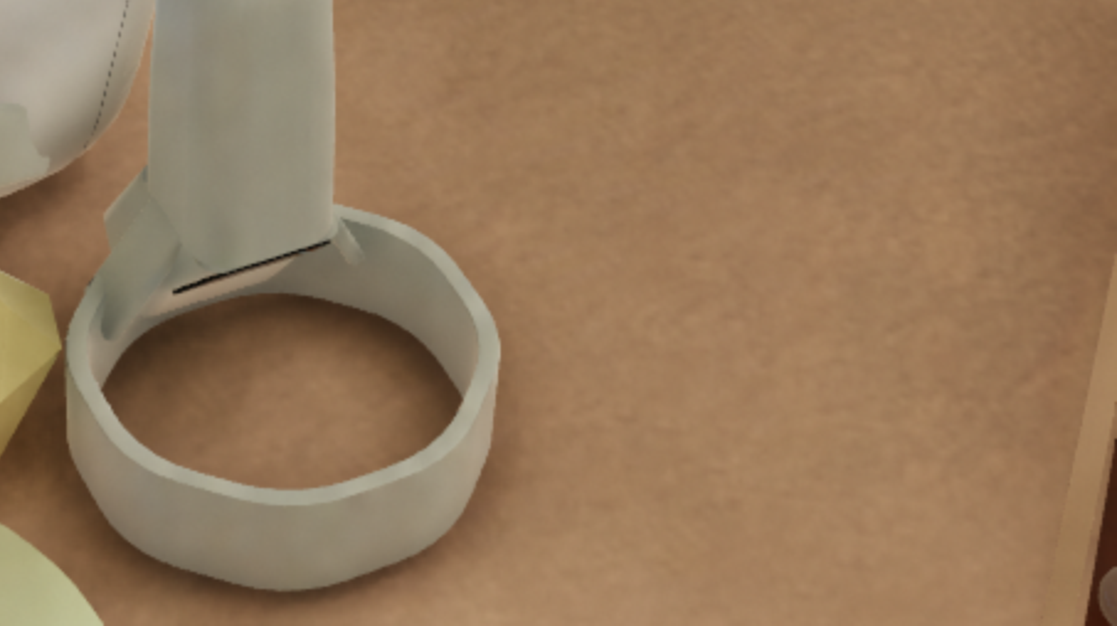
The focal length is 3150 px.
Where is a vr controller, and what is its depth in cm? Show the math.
Position in the image: (277, 213)
Edge pixels: (115, 200), (470, 285)
Size in the image = sqrt((470 - 115)^2 + (285 - 200)^2) = 365 px
Real size: about 7.8 cm
Depth = focal length * real size / size in the image = 3150 * 7.8 / 365 = 67.3 cm
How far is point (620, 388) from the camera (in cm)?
69.9
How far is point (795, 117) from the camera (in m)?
0.771
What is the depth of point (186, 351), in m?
0.698
